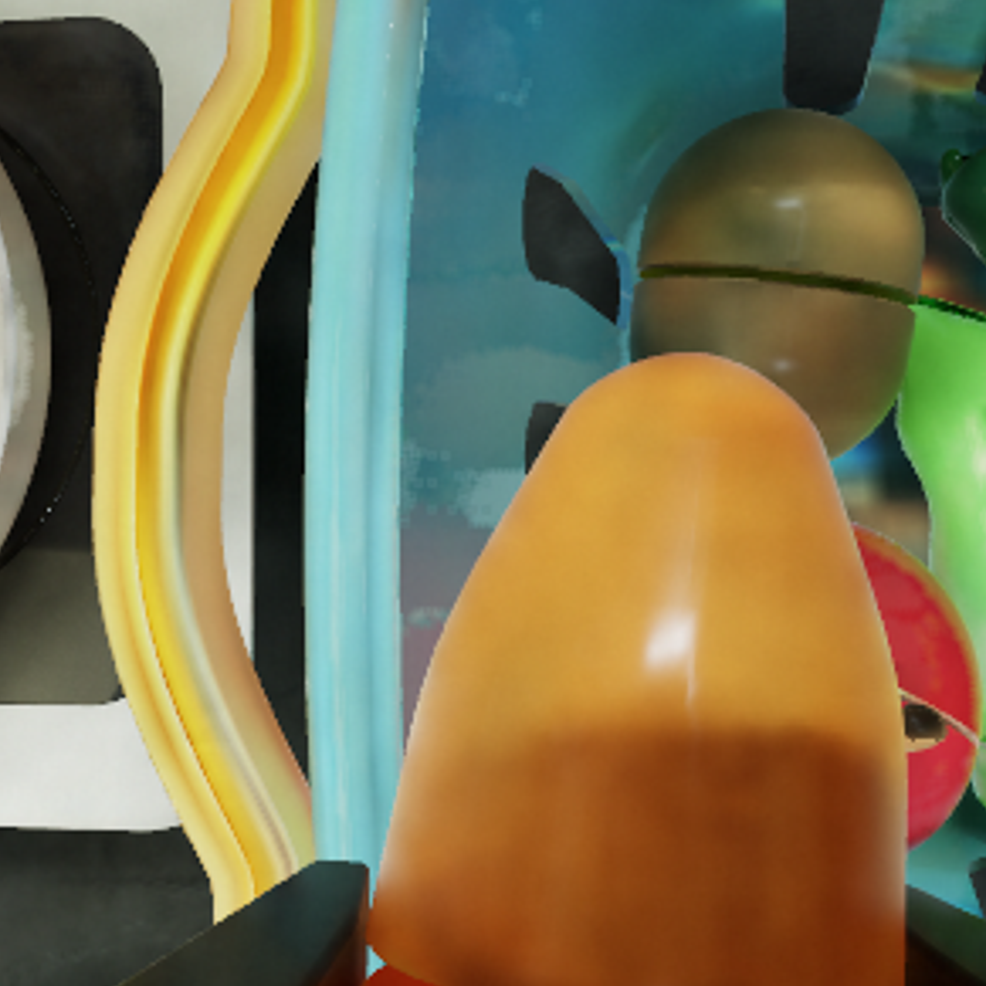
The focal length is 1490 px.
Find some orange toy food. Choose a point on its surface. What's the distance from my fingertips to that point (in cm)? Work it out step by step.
Where the fingertips would meet: at (582, 946), depth ≈ 10.9 cm
Orange toy food: at (598, 787), depth ≈ 8.1 cm
Ahead = object depth - fingertip depth = 8.1 - 10.9 = -2.8 cm
Right of the fingertips ≈ -0.3 cm
Down from the fingertips ≈ -1.8 cm
Straight-line distance = sqrt(ahead^2 + right^2 + down^2) = sqrt((-2.8)^2 + (-0.3)^2 + (-1.8)^2) = 3.3 cm
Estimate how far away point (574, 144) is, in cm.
20.2
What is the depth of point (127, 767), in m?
0.244
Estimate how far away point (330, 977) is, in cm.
8.5
